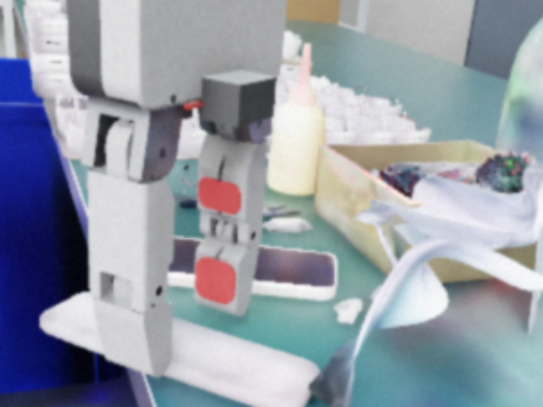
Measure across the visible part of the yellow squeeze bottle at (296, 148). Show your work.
Real size ≈ 9.8 cm
Edge pixels: (289, 194), (304, 106)
Size in the image = √((304 − 289)² + (194 − 106)²) = 89 px
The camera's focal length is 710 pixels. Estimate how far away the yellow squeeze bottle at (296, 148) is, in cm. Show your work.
Depth = focal length × real size ÷ size in the image = 710 × 9.8 ÷ 89 = 78.2 cm
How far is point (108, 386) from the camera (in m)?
1.771
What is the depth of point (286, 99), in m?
1.154
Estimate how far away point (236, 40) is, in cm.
39.6
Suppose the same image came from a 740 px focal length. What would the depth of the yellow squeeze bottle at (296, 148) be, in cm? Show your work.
Depth = focal length × real size ÷ size in the image = 740 × 9.8 ÷ 89 = 81.5 cm
